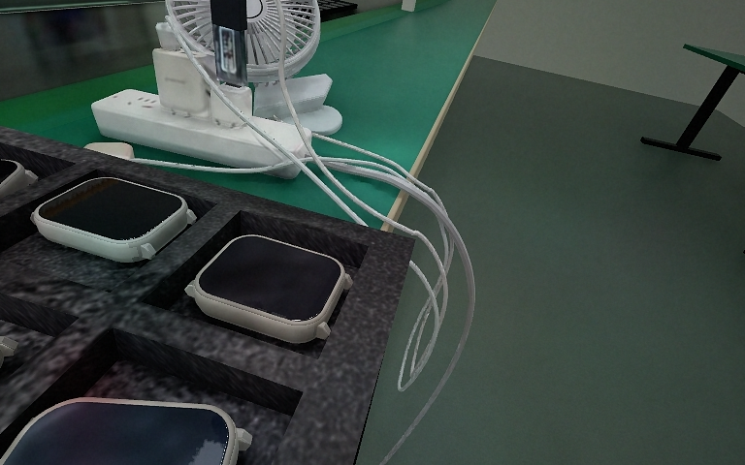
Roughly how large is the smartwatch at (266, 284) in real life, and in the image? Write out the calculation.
Physical span ≈ 4.8 cm
Edge pixels: (205, 264), (334, 307)
Span in the image = √((334 - 205)² + (307 - 264)²) = 136 px
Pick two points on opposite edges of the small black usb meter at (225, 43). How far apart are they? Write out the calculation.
Physical span ≈ 2.6 cm
Edge pixels: (213, 43), (245, 43)
Span in the image = 245 - 213 = 32 px
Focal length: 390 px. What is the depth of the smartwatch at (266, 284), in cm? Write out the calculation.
Depth = focal length · physical span / span in the image = 390 · 4.8 / 136 = 13.8 cm
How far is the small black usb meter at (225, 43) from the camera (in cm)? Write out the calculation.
Depth = focal length · physical span / span in the image = 390 · 2.6 / 32 = 31.7 cm
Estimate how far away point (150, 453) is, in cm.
8.7
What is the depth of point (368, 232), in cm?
16.7
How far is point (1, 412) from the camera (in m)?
0.089
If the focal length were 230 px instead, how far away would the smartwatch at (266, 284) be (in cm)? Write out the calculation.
Depth = focal length · physical span / span in the image = 230 · 4.8 / 136 = 8.1 cm
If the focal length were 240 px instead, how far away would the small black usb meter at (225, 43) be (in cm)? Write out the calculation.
Depth = focal length · physical span / span in the image = 240 · 2.6 / 32 = 19.5 cm
